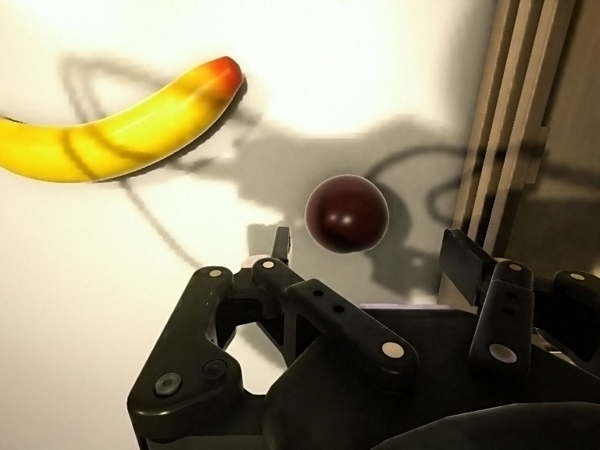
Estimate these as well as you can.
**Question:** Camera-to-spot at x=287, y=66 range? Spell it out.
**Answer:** two hundred one millimetres

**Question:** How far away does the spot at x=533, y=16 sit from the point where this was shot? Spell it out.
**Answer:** one hundred sixty-three millimetres

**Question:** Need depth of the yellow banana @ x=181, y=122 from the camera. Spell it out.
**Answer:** one hundred eighty-one millimetres

